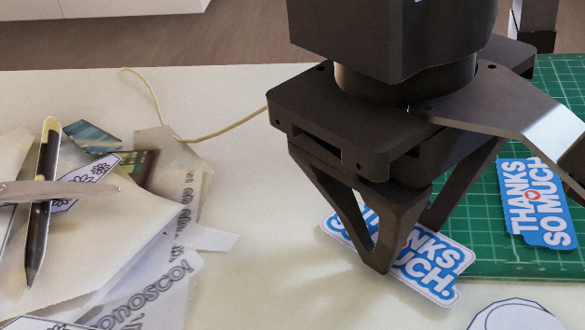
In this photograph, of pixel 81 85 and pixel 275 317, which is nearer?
pixel 275 317

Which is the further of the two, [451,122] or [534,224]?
[534,224]

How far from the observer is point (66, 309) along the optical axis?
317 millimetres

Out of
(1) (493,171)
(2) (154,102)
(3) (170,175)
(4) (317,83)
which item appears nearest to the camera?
(4) (317,83)

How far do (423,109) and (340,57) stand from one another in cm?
3.6

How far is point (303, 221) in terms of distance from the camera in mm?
354

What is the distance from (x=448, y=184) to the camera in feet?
1.005

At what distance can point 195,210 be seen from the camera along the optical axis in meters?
0.369

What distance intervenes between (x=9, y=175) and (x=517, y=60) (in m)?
0.309

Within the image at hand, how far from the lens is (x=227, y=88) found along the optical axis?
48.2 centimetres

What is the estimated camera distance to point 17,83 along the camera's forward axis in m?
0.524

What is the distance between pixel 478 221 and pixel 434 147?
4.35 inches

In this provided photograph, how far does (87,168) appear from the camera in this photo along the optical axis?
40.3cm

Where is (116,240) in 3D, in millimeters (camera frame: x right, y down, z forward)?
(-94, 40, 344)

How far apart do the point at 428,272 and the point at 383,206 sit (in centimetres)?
7.5

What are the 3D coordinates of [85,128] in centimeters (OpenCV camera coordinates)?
(-14.2, -2.5, 43.8)

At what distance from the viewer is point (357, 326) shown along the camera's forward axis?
0.960ft
